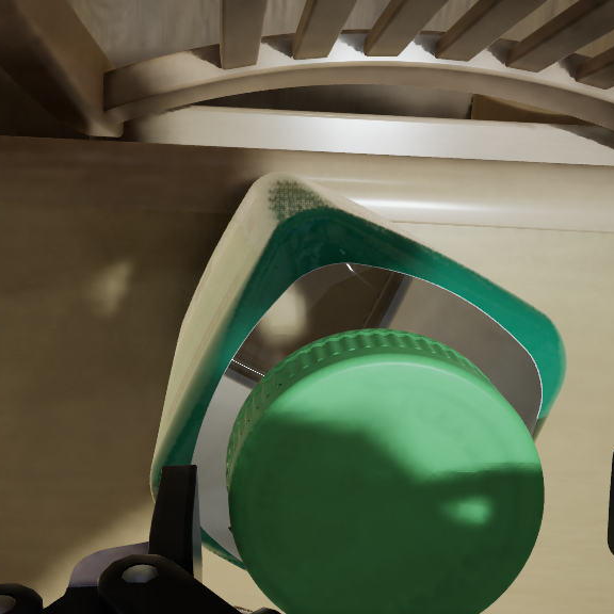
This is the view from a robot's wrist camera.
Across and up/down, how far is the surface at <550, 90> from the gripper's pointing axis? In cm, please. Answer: 18 centimeters to the right; 10 centimeters up
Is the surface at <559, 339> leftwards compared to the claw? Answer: no
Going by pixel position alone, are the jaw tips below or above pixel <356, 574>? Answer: above
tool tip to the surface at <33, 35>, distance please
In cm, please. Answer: around 25 centimeters
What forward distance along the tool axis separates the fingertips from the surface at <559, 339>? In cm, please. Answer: around 2 centimeters
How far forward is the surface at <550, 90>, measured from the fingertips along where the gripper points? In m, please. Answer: around 0.39 meters
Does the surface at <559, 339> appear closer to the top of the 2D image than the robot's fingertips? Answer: yes
